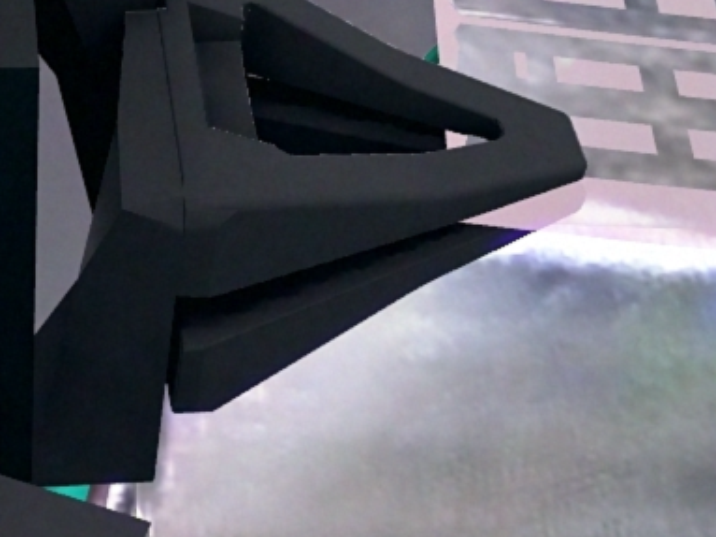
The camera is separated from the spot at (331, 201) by 10.1 inches.
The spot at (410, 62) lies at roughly 11.6 inches from the camera.
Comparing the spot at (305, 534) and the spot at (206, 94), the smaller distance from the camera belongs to the spot at (206, 94).
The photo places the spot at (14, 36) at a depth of 8.7 inches.
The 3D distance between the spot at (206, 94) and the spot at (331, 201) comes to 1.2 inches.
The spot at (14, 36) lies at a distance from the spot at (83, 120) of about 3.0 inches.
